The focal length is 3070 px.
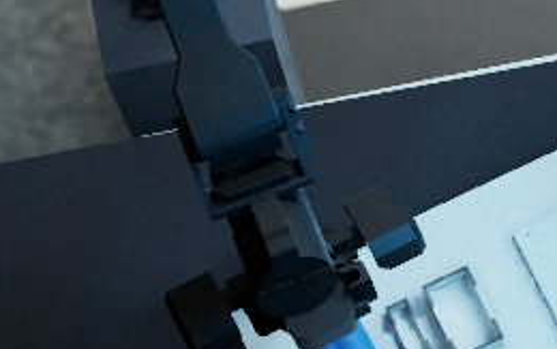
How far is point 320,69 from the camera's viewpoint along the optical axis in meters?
3.08

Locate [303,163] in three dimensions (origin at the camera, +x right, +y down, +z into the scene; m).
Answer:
(0.017, -0.007, 2.082)

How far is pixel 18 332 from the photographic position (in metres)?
2.42

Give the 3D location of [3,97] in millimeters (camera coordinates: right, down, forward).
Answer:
(-308, -86, 3444)

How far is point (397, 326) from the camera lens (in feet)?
7.77

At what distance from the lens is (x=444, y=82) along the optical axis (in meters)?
2.45

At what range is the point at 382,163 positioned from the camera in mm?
2431

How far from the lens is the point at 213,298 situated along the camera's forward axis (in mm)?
2198

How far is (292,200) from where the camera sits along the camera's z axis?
2.09 m

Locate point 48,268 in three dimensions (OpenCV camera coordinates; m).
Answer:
(-0.182, 0.074, 2.433)

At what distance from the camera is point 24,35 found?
3469 mm

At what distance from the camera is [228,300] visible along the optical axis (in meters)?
2.20
